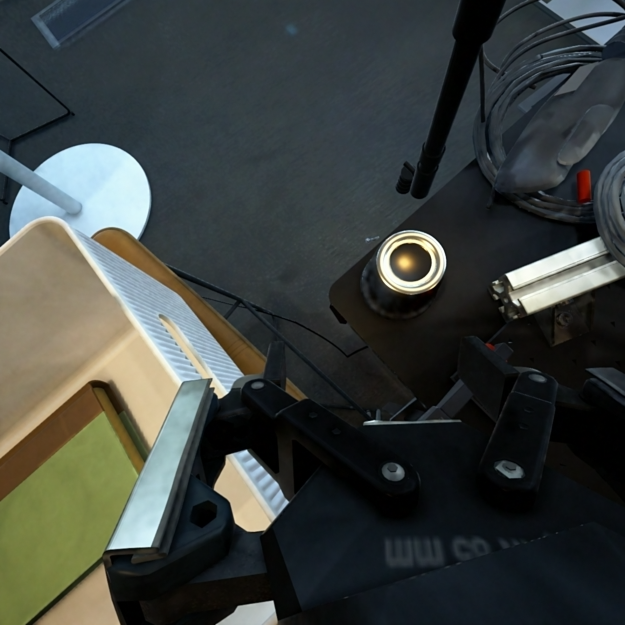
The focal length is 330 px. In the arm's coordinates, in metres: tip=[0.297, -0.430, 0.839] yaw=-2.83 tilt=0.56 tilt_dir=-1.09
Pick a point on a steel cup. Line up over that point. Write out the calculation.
Steel cup: at (404, 284)
Where the gripper would land: (351, 373)
Offset right in the image: about 0.038 m
Offset up in the image: about 0.057 m
Image right, in the arm's axes = (cos(yaw), sin(yaw)) = (cos(-2.83), sin(-2.83)) = (-0.952, -0.307)
Image up, in the arm's axes = (-sin(yaw), cos(yaw)) = (0.307, -0.952)
Move = offset right * image right + offset up * image up = 0.038 * (-0.952, -0.307) + 0.057 * (0.307, -0.952) = (-0.019, -0.066) m
Goal = tip + move = (0.297, -0.430) + (-0.019, -0.066) = (0.278, -0.496) m
Distance to move = sqrt((-0.019)^2 + (-0.066)^2) = 0.069 m
Lined up before the move (within 0.02 m)? 0.069 >= 0.02, so no
